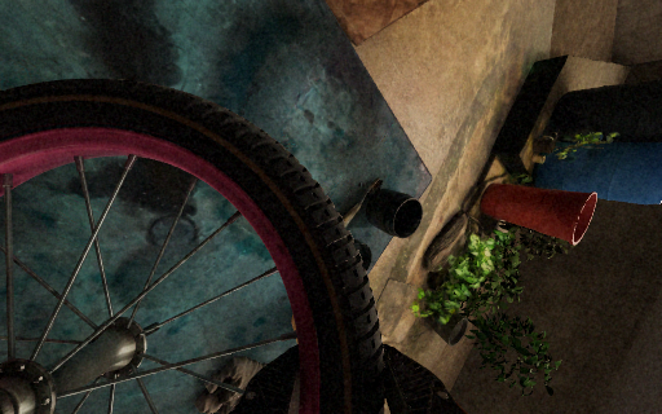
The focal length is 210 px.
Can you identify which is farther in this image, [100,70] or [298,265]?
[100,70]

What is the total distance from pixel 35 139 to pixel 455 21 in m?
1.98

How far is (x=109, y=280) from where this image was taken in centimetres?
26.5

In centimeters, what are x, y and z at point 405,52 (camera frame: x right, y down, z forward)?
(43.5, -90.3, 124.5)

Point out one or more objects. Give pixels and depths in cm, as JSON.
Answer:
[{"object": "dark green jar", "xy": [402, 207], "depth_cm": 45.2}, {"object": "beige toothbrush", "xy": [348, 217], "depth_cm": 41.7}, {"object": "pink rimmed bicycle wheel", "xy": [327, 274], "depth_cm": 12.3}]

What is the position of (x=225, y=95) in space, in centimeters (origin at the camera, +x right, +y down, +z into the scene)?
(-13.6, -14.4, 27.5)

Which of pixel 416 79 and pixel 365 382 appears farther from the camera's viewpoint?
pixel 416 79

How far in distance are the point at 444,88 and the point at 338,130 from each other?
152.3 centimetres

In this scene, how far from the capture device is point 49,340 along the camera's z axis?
0.525 feet

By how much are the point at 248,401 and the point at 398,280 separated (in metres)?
1.88

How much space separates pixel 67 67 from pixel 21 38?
3.0 centimetres

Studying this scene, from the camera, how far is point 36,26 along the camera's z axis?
18.9cm

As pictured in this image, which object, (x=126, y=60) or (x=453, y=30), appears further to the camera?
(x=453, y=30)

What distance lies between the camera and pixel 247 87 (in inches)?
11.20

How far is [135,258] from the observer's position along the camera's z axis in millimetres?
273

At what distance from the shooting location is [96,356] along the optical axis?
14.3 centimetres

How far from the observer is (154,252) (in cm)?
28.3

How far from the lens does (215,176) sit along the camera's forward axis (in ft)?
0.46
